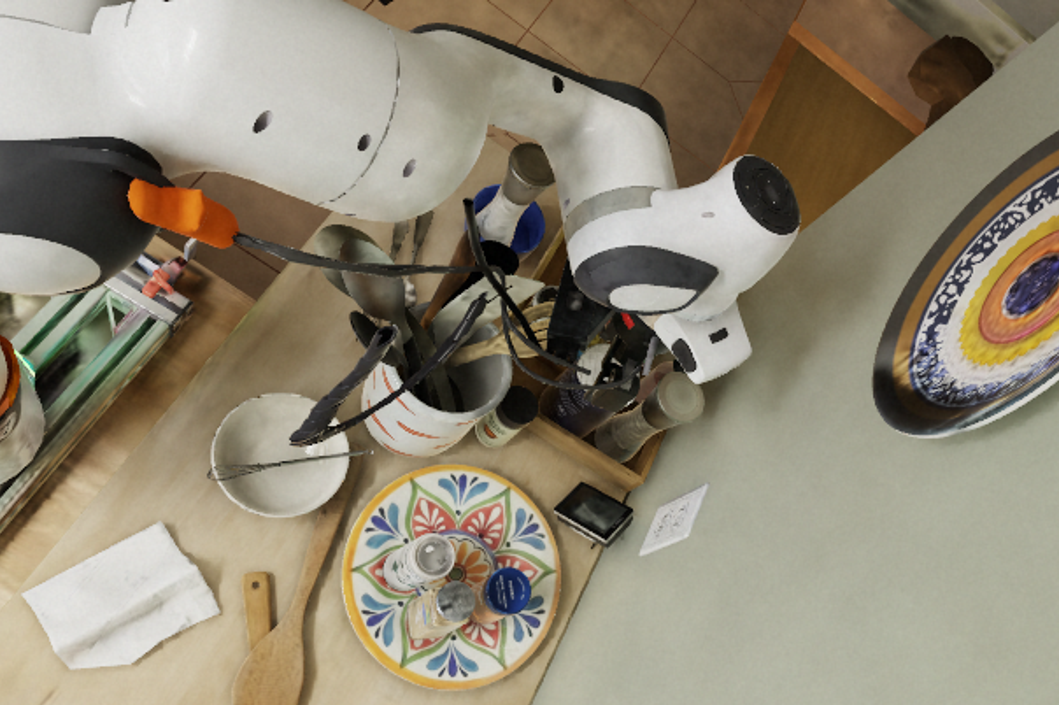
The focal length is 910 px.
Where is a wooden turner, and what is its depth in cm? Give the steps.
Position in the image: (260, 605)
Edges: (254, 571), (260, 641)
Apparent size = √((260 − 254)² + (641 − 571)²) = 70 px
True size ≈ 7.5 cm
Distance = focal length × true size ÷ apparent size = 910 × 7.5 ÷ 70 = 97.5 cm
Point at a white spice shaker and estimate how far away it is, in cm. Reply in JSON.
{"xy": [400, 572], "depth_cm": 100.3}
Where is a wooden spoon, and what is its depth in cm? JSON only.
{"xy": [262, 695], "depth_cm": 95.6}
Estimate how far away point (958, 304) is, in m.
0.717
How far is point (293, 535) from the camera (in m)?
1.036
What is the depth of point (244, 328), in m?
1.091
